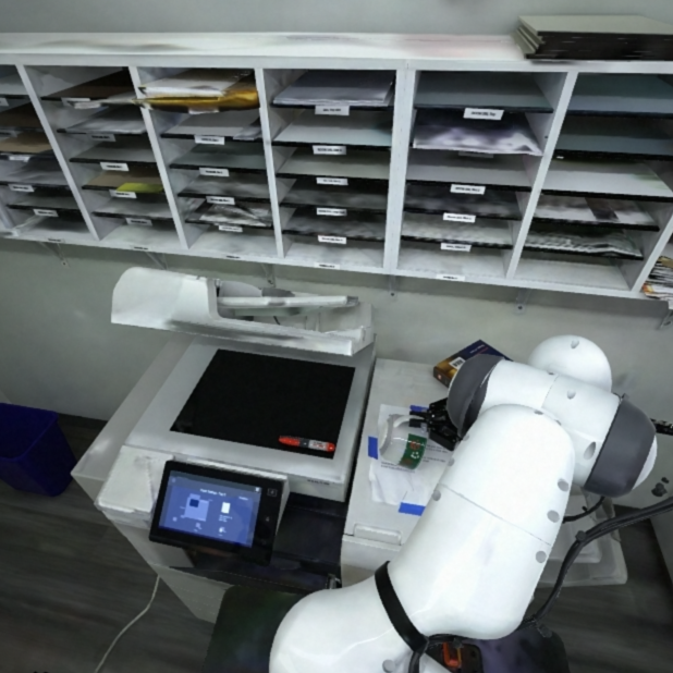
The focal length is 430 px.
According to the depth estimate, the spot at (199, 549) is 94.6 cm from the camera.
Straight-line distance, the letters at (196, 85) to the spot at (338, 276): 69.6 cm.
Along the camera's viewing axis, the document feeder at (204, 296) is 90.5 cm out.
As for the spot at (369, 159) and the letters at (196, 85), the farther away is the spot at (369, 159).
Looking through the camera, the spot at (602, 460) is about 42.0 cm away.
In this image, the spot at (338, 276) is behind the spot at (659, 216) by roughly 56.4 cm.
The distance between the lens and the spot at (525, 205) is 82.2 cm.
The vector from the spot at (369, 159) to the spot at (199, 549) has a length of 93.2 cm.
